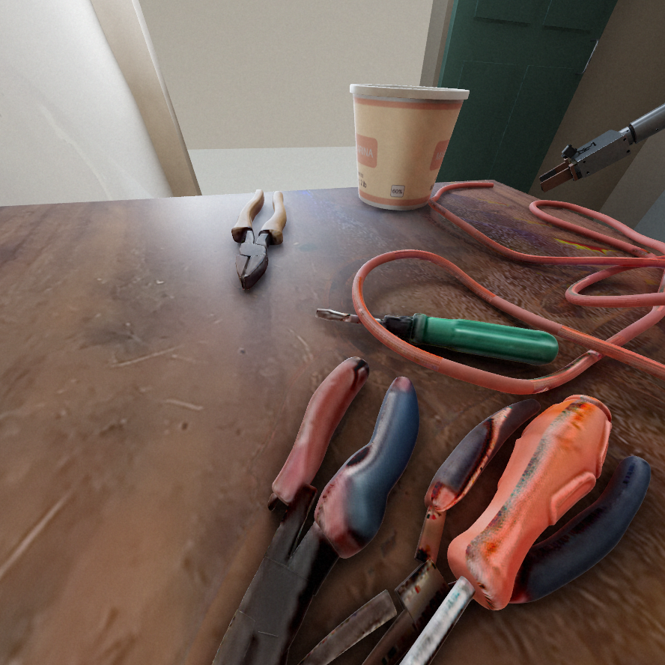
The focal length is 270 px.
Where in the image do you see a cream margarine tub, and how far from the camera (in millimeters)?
[393,172], 318 millimeters

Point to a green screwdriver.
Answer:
[493, 334]

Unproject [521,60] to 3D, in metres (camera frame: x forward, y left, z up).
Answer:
(1.360, -1.010, 1.447)

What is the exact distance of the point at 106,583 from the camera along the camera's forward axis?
0.312ft

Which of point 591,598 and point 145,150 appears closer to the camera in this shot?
point 591,598

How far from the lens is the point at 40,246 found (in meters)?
0.27

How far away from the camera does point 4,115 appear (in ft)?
1.72

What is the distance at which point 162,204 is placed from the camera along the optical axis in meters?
0.36

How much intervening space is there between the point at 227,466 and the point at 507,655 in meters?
0.12

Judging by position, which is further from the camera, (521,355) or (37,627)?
(521,355)

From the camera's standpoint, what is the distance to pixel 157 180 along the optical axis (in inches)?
49.48

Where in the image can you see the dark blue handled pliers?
(427,585)

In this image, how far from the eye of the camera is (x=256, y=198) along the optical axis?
1.101 ft

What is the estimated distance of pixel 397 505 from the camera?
0.353ft

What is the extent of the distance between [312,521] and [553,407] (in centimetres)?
12.4

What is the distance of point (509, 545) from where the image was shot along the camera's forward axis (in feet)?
0.26

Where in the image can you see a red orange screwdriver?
[530,501]

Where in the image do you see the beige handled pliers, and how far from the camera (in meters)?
(250, 275), 0.211 meters

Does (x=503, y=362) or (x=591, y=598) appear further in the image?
(x=503, y=362)

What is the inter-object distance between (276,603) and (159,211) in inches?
15.67

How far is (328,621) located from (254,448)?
67 mm

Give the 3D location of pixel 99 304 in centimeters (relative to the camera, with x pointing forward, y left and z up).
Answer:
(20.8, 17.0, 2.1)
